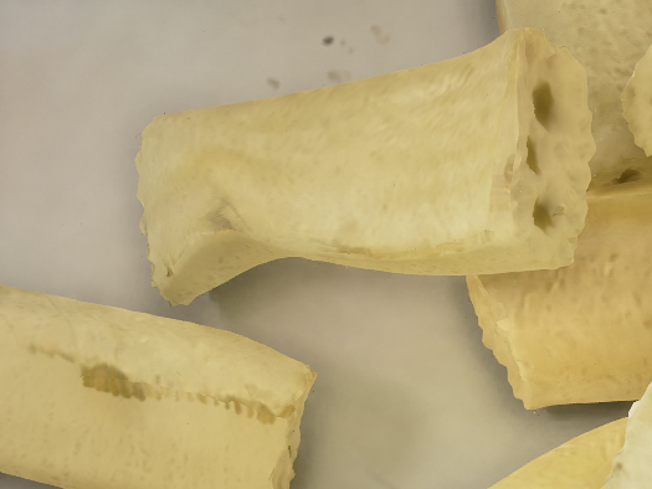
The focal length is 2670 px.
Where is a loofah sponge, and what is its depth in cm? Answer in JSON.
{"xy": [461, 181], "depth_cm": 74.1}
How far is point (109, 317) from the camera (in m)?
0.780
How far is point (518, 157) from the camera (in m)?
0.726
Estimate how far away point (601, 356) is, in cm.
79.4
